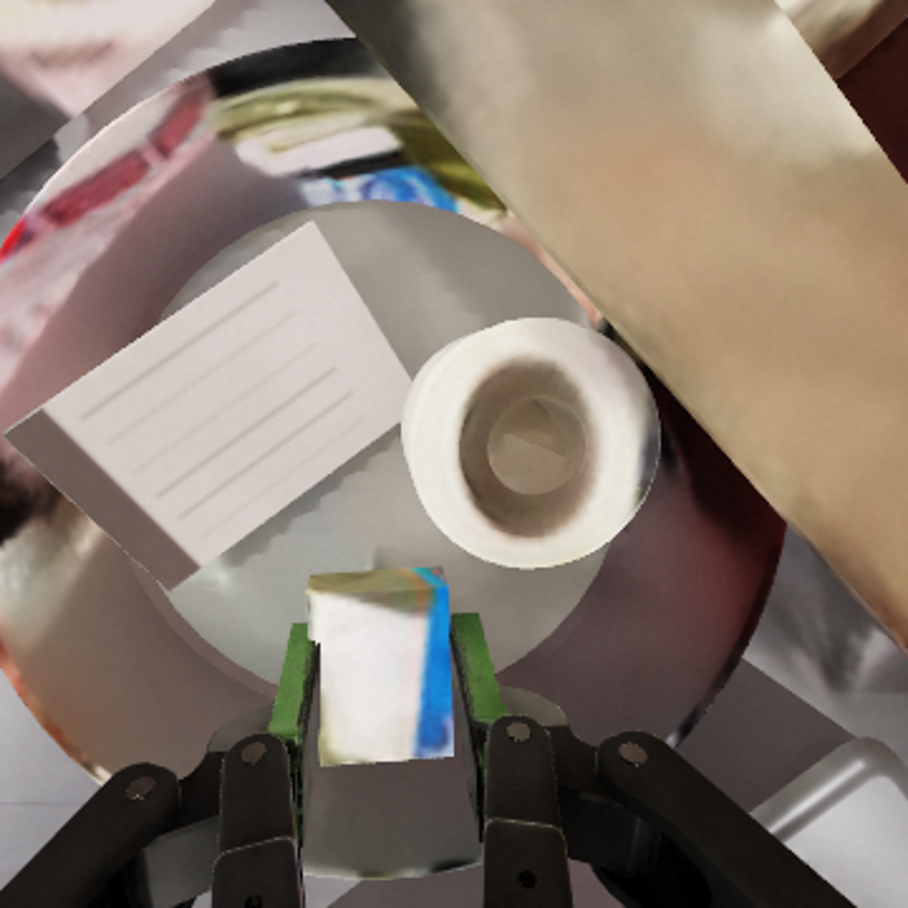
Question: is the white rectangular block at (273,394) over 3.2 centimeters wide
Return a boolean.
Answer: True

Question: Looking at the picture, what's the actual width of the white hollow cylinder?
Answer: Approx. 6 centimeters

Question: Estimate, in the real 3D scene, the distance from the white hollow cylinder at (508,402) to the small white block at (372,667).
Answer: Approx. 7 centimeters

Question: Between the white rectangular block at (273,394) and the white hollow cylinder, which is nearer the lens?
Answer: The white hollow cylinder

